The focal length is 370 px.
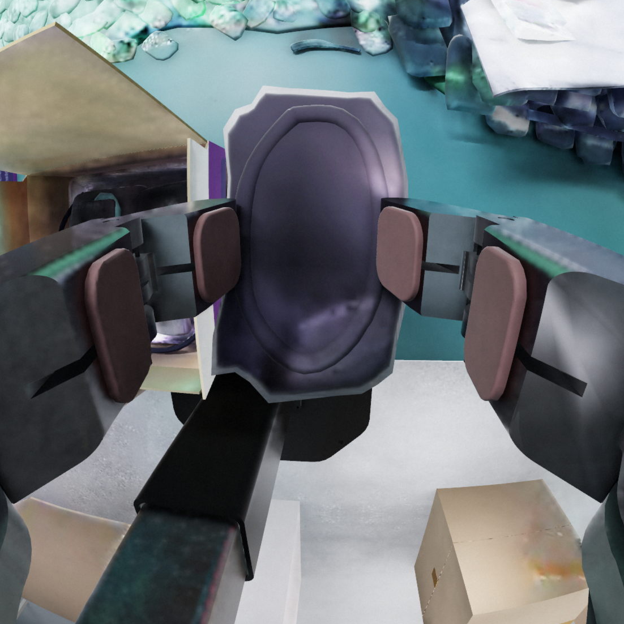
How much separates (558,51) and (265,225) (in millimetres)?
256

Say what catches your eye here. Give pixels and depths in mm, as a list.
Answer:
- white flat sheet (622, 42): 154 mm

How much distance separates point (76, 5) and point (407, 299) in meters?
0.48

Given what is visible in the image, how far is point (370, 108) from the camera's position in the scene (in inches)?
5.70

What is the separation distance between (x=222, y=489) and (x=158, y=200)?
330mm

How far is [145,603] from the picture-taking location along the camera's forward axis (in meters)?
0.25

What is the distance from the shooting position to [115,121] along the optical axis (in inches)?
6.71

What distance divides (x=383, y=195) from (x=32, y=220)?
0.981ft

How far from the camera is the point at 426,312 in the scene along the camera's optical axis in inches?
4.52

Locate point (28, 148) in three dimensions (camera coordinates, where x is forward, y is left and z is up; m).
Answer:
(0.181, 0.187, 0.109)

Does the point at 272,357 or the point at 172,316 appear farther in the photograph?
the point at 272,357

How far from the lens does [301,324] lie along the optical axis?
0.487 feet

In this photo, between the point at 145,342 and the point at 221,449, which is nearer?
the point at 145,342

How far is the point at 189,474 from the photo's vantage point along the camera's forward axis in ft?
1.41

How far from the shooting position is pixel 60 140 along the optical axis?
0.18 metres

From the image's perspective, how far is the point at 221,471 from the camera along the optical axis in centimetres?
43.8

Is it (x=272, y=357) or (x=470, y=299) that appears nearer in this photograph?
(x=470, y=299)

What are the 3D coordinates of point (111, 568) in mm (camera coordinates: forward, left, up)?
(278, 204, -257)
